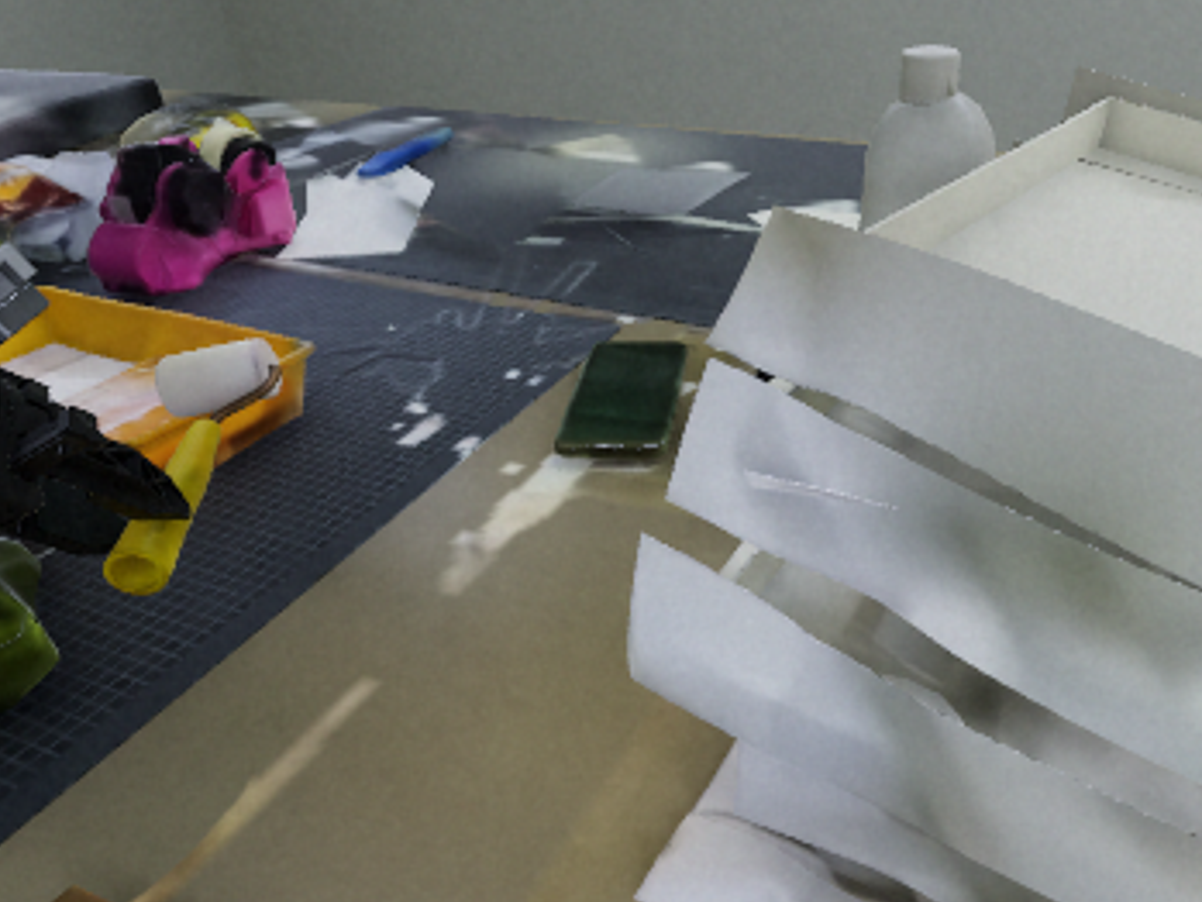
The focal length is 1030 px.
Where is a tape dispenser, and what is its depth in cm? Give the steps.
Position in the image: (160, 225)
Endpoints: (89, 238), (285, 180)
Apparent size = sqrt((285 - 89)**2 + (238 - 180)**2) = 204 px
Physical size ~ 18.8 cm
Depth = focal length * physical size / apparent size = 1030 * 18.8 / 204 = 94.9 cm
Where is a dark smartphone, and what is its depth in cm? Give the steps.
Position in the image: (638, 383)
Endpoints: (568, 396), (677, 402)
Apparent size = sqrt((677 - 568)**2 + (402 - 396)**2) = 109 px
Physical size ~ 8.0 cm
Depth = focal length * physical size / apparent size = 1030 * 8.0 / 109 = 75.6 cm
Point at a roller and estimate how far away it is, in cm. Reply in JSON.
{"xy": [198, 383], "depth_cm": 55.5}
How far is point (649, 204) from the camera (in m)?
1.139
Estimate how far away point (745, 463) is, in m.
0.333
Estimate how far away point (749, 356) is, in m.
0.345
